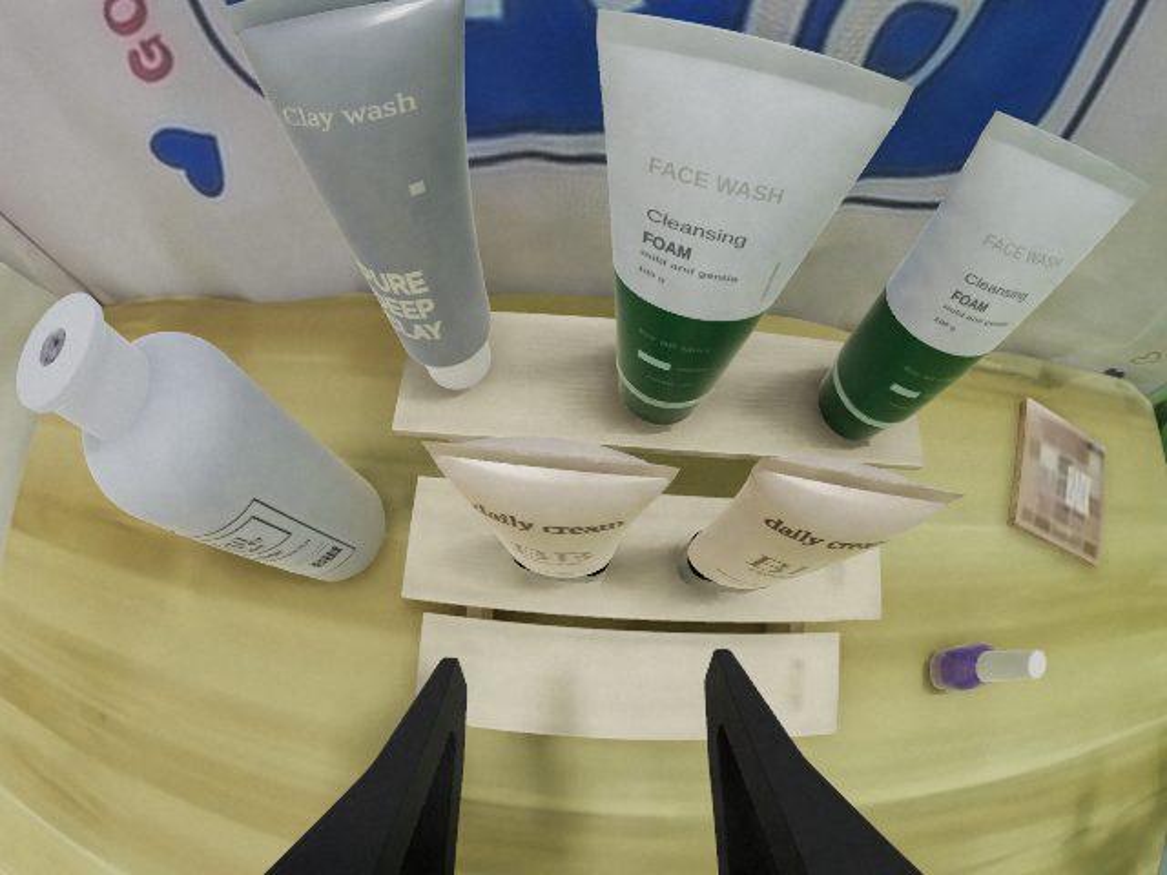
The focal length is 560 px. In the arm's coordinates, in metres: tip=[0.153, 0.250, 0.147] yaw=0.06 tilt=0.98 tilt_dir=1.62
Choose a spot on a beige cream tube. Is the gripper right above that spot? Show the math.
Beige cream tube: at (531, 483)
Spot straight below the gripper: (579, 654)
Error right in the picture ~ -0.010 m
Error up in the picture ~ 0.035 m
Picture right, in the arm's axes = (cos(yaw), sin(yaw)) = (cos(0.06), sin(0.06)) = (0.998, 0.060)
Picture up, in the arm's axes = (-sin(yaw), cos(yaw)) = (-0.060, 0.998)
Move = error right * picture right + error up * picture up = -0.010 * (0.998, 0.060) + 0.035 * (-0.060, 0.998) = (-0.012, 0.034) m
Target = tip + move = (0.153, 0.250) + (-0.012, 0.034) = (0.141, 0.284) m
Distance to move = sqrt((-0.012)**2 + 0.034**2) = 0.036 m
Lined up (within 0.02 m)? 0.036 >= 0.02, so no
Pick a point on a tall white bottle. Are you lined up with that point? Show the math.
Tall white bottle: at (250, 505)
Spot straight below the gripper: (579, 654)
Error right in the picture ~ -0.111 m
Error up in the picture ~ 0.043 m
Picture right, in the arm's axes = (cos(yaw), sin(yaw)) = (cos(0.06), sin(0.06)) = (0.998, 0.060)
Picture up, in the arm's axes = (-sin(yaw), cos(yaw)) = (-0.060, 0.998)
Move = error right * picture right + error up * picture up = -0.111 * (0.998, 0.060) + 0.043 * (-0.060, 0.998) = (-0.113, 0.036) m
Target = tip + move = (0.153, 0.250) + (-0.113, 0.036) = (0.040, 0.286) m
Distance to move = sqrt((-0.113)**2 + 0.036**2) = 0.119 m
Lined up (within 0.02 m)? 0.119 >= 0.02, so no
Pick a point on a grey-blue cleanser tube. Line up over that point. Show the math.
Grey-blue cleanser tube: at (334, 90)
Spot straight below the gripper: (579, 654)
Error right in the picture ~ -0.044 m
Error up in the picture ~ 0.090 m
Picture right, in the arm's axes = (cos(yaw), sin(yaw)) = (cos(0.06), sin(0.06)) = (0.998, 0.060)
Picture up, in the arm's axes = (-sin(yaw), cos(yaw)) = (-0.060, 0.998)
Move = error right * picture right + error up * picture up = -0.044 * (0.998, 0.060) + 0.090 * (-0.060, 0.998) = (-0.049, 0.087) m
Target = tip + move = (0.153, 0.250) + (-0.049, 0.087) = (0.104, 0.337) m
Distance to move = sqrt((-0.049)**2 + 0.087**2) = 0.100 m
Lined up before moving (within 0.02 m)? 0.100 >= 0.02, so no
